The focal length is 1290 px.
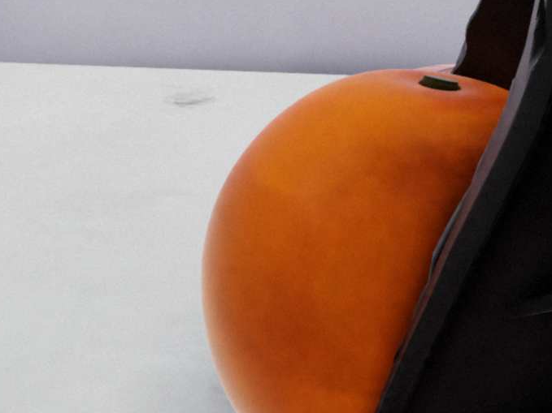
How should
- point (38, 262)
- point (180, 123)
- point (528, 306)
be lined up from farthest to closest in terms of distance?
point (180, 123) → point (38, 262) → point (528, 306)

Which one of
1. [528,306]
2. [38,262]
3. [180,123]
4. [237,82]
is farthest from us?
[237,82]

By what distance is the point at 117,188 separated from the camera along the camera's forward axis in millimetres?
654

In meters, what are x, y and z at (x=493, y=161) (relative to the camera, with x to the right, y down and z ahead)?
(0.030, -0.006, 0.175)

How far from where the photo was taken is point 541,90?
0.538ft

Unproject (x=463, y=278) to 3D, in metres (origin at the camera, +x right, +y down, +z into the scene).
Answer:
(0.027, 0.010, 0.186)

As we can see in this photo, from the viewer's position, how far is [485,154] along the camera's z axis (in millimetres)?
182

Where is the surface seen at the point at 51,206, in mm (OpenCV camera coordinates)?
(-109, 0, 635)

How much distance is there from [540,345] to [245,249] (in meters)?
0.051

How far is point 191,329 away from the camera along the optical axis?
20.87 inches

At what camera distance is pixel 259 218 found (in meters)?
0.212

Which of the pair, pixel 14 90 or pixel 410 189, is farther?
pixel 14 90

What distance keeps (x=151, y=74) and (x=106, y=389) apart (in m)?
0.352

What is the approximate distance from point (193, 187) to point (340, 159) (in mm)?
450

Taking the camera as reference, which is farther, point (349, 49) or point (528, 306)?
point (349, 49)

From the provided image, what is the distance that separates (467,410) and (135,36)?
0.665 meters

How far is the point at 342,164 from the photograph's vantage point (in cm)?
20.7

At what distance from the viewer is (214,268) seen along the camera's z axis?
8.76 inches

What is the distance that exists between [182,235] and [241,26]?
0.257 meters

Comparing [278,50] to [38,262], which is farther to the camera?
[278,50]

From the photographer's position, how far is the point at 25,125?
0.730 m

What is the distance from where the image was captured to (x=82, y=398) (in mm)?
485
